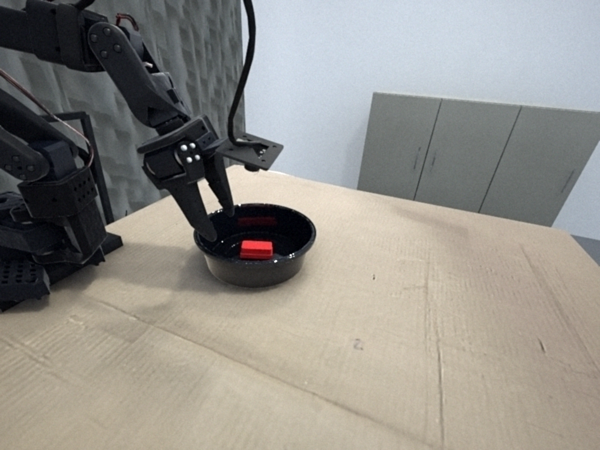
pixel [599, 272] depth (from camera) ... 37.9 cm
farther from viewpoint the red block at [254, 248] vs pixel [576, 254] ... pixel [576, 254]
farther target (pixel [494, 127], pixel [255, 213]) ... pixel [494, 127]
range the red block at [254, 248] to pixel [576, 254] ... 46.7 cm
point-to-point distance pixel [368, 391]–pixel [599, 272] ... 38.8 cm
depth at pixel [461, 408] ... 21.1 cm
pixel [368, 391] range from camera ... 21.8 cm
